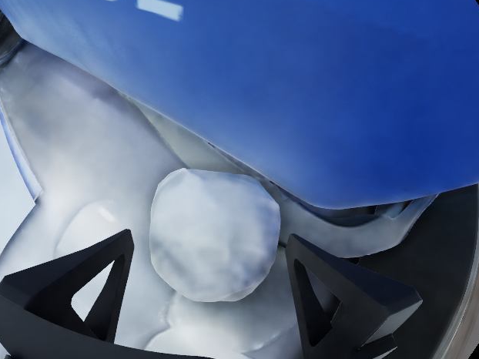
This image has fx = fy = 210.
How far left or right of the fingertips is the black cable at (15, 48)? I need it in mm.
Lining my fingers up with the black cable at (15, 48) takes a sideways move of 287 mm left.
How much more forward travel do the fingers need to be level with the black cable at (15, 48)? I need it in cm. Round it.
The approach depth from the fingertips to the black cable at (15, 48) is about 14 cm.
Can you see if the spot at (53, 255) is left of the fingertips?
Yes.
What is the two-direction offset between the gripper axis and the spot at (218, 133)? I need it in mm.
The sideways and vertical offset from the gripper's axis to the spot at (218, 133) is 5 mm right and 52 mm up.
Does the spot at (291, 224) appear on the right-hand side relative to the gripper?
Yes.
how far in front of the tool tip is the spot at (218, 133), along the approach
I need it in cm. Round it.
Ignoring sideways offset, the spot at (218, 133) is ahead of the fingertips along the gripper's pointing direction by 3 cm.
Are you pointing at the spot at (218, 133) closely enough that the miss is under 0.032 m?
No.
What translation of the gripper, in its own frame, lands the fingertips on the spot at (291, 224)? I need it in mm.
The hand-frame displacement from the fingertips to the spot at (291, 224) is 62 mm right, 19 mm down and 38 mm forward.
